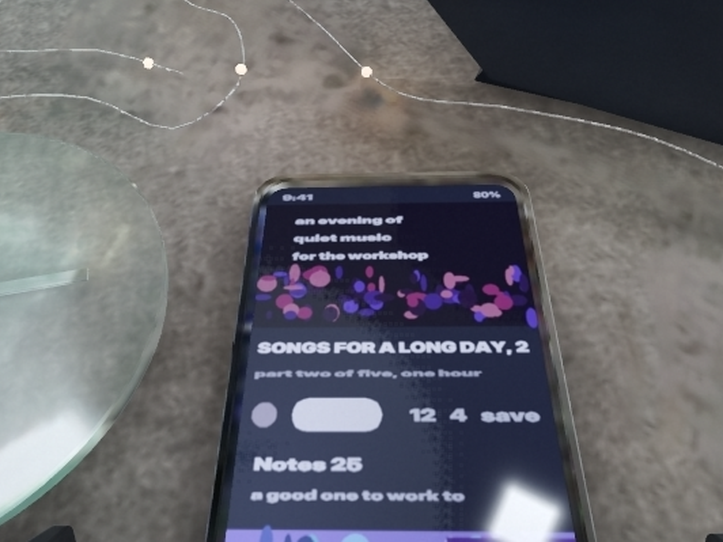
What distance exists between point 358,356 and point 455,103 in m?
0.094

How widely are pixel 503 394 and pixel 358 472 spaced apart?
1.36 inches

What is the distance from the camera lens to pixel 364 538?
0.408 feet

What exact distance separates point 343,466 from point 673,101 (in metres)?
0.140

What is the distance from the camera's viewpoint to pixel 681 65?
0.183m

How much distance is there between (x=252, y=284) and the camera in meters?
0.160

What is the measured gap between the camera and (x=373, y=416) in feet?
0.455

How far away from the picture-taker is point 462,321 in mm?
152

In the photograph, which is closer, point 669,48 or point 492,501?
point 492,501

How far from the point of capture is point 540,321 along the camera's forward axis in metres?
0.152

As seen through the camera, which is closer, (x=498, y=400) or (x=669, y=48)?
(x=498, y=400)

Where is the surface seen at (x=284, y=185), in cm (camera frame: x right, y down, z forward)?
(-2.1, -2.3, 17.9)

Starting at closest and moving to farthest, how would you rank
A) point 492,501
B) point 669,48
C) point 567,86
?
1. point 492,501
2. point 669,48
3. point 567,86

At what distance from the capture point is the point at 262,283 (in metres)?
0.160

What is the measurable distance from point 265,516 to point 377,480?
22mm

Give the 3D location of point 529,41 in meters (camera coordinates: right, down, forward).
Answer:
(0.048, -0.066, 0.195)

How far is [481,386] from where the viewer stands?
0.142 m

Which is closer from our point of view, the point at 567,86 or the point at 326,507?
the point at 326,507

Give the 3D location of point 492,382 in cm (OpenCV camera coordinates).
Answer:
(2.8, 2.4, 14.3)

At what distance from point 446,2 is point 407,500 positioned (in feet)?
0.462

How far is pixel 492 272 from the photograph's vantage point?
6.29 inches

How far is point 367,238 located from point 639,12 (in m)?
0.093

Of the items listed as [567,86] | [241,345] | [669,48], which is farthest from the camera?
[567,86]
